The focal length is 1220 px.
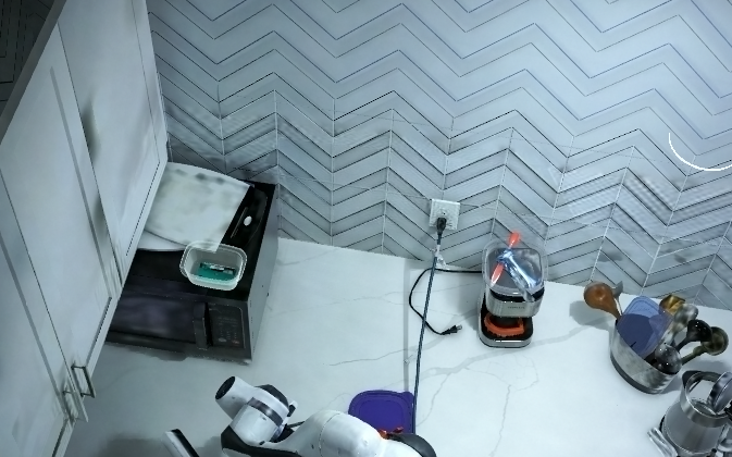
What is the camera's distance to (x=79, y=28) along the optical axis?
7.838ft

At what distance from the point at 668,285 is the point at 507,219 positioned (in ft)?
1.68

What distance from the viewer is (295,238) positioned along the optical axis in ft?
11.64

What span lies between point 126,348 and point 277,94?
838mm

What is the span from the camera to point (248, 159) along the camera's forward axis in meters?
3.28

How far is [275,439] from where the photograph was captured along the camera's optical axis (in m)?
2.89

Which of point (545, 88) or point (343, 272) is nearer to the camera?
point (545, 88)

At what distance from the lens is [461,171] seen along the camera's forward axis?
10.381 feet

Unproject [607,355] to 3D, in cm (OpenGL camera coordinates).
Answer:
(66.4, -34.9, -336.0)

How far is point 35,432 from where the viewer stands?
2537 mm

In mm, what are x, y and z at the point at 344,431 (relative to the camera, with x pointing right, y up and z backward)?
(-45, -424, -2556)

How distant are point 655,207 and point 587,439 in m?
0.63

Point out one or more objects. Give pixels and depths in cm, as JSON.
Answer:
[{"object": "wooden spoon", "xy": [596, 293], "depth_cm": 320.2}, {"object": "utensil container", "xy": [647, 373], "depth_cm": 320.6}, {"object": "clear plastic container", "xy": [224, 252], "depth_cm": 306.8}]

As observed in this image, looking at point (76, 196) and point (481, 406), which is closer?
point (76, 196)

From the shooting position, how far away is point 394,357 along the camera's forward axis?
10.944 ft

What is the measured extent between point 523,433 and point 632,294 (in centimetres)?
55.7

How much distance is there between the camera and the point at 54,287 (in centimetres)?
248.3

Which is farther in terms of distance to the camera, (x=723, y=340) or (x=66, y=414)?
(x=723, y=340)
